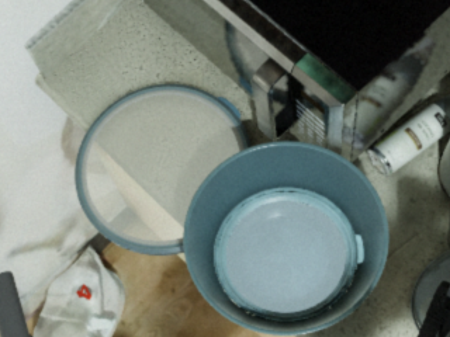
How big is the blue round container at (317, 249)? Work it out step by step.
Physical span ≈ 22.1 cm
Opposite edges: (236, 304), (335, 205)
Span in the image = sqrt((335 - 236)^2 + (304 - 205)^2) = 140 px
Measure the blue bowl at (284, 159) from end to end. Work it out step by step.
Physical span ≈ 29.5 cm
Opposite edges: (195, 283), (376, 193)
Span in the image = sqrt((376 - 195)^2 + (283 - 193)^2) = 202 px
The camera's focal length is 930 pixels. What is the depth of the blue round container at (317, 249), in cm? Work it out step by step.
Distance = focal length * physical span / span in the image = 930 * 22.1 / 140 = 146.8 cm
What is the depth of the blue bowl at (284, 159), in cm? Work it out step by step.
Distance = focal length * physical span / span in the image = 930 * 29.5 / 202 = 135.8 cm
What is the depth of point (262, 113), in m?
1.376
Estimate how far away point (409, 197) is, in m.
1.455
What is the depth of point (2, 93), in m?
1.601
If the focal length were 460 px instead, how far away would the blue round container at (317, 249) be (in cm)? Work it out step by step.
Distance = focal length * physical span / span in the image = 460 * 22.1 / 140 = 72.6 cm
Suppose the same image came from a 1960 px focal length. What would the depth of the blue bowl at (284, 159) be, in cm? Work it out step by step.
Distance = focal length * physical span / span in the image = 1960 * 29.5 / 202 = 286.2 cm
